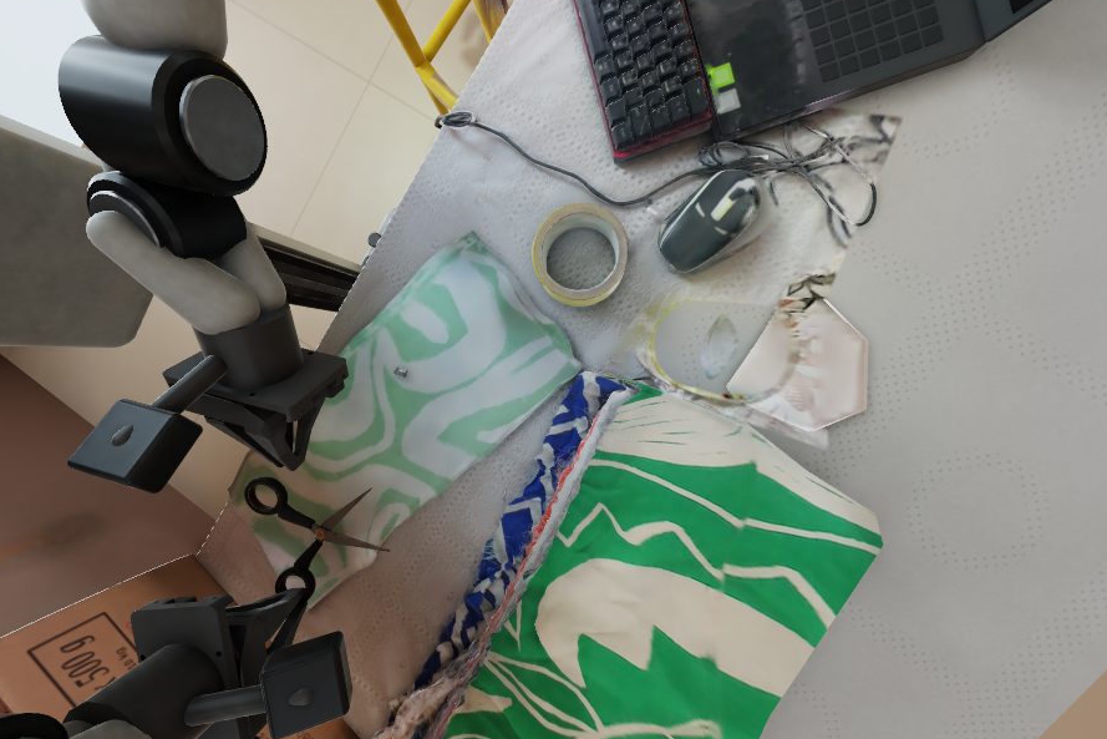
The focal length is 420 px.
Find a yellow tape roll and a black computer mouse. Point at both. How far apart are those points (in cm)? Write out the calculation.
Yellow tape roll: pixel (562, 219), depth ≈ 44.6 cm
Black computer mouse: pixel (729, 212), depth ≈ 42.3 cm
Difference across the image ≈ 16.8 cm
Depth difference = 44.6 - 42.3 = 2.3 cm
Distance = √(difference across the image² + depth difference²) = √(16.8² + 2.3²) = 17.0 cm
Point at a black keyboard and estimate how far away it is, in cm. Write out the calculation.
Position in the image: (628, 35)
Edge pixels: (580, 33), (684, 6)
Apparent span = √((684 - 580)² + (33 - 6)²) = 107 px
True span ≈ 10.5 cm
Distance from the camera = focal length × true span / apparent span = 420 × 10.5 / 107 = 41.2 cm
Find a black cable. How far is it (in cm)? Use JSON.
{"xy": [732, 165], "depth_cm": 44.3}
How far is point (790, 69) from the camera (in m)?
0.418
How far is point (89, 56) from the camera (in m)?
0.187
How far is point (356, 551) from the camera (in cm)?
54.7
